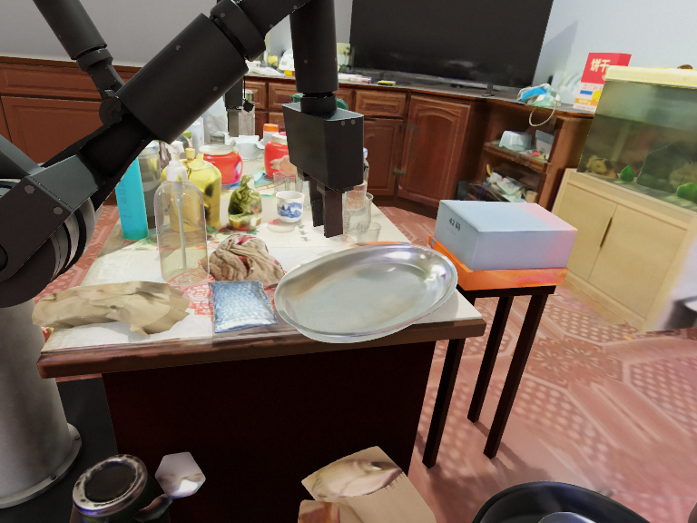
The segment joining the dark round container seen at <123, 493> and the olive-green ornament seen at <242, 202> has a length of 54 cm.
Of the clear pump bottle seen at <174, 265> and the blue-grey box seen at <462, 233>, the one nearer the lens is the clear pump bottle.
Measured in 3D, the distance from the oval metal tray seen at <320, 303> to the clear pump bottle seen at <174, 265> is 23 cm.
The camera sees the olive-green ornament seen at <242, 202> at a depth of 88 cm.
The crumpled beige cloth seen at <66, 309> appears at a camera distance of 55 cm.
